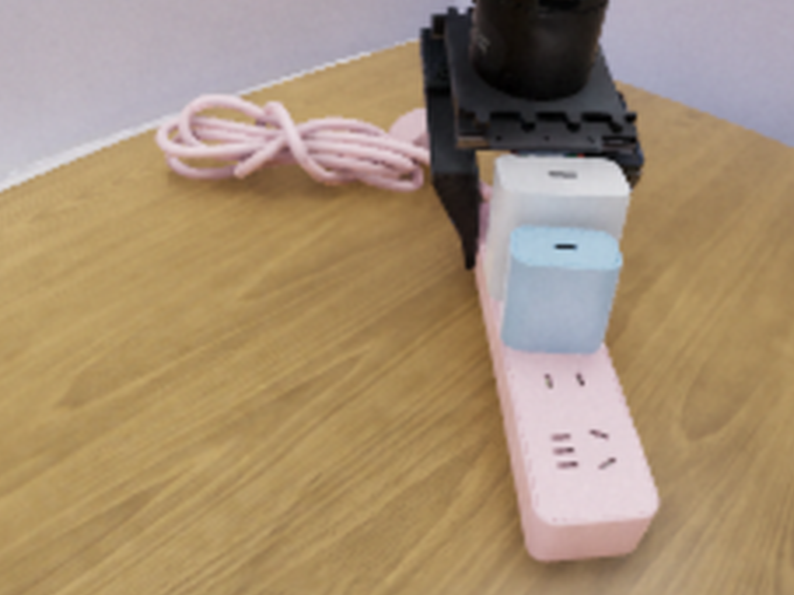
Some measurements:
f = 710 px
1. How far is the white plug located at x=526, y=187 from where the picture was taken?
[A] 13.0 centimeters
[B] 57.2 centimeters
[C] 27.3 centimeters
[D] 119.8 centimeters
[C]
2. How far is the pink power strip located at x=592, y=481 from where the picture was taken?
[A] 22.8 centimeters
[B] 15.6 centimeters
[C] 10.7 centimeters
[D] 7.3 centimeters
[A]
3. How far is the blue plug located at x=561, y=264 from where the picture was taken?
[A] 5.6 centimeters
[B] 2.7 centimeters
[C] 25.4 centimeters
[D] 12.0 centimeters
[C]
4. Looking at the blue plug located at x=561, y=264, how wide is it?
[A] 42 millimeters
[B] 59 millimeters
[A]
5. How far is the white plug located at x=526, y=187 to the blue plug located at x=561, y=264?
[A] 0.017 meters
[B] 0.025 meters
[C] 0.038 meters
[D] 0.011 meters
[C]
